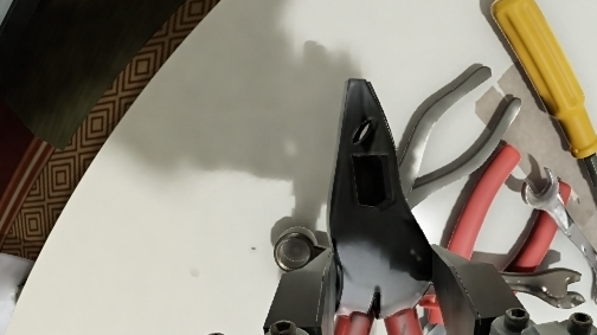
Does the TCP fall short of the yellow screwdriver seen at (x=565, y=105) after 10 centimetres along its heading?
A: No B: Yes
A
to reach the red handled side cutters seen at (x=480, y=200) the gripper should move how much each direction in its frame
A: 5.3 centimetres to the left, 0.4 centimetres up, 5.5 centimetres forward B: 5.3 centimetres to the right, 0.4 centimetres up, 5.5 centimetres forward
B
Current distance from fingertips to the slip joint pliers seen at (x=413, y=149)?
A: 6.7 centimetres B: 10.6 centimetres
A
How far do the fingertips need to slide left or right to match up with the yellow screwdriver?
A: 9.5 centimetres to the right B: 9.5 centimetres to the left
A
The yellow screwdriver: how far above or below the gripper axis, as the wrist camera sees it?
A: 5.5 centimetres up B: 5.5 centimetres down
A
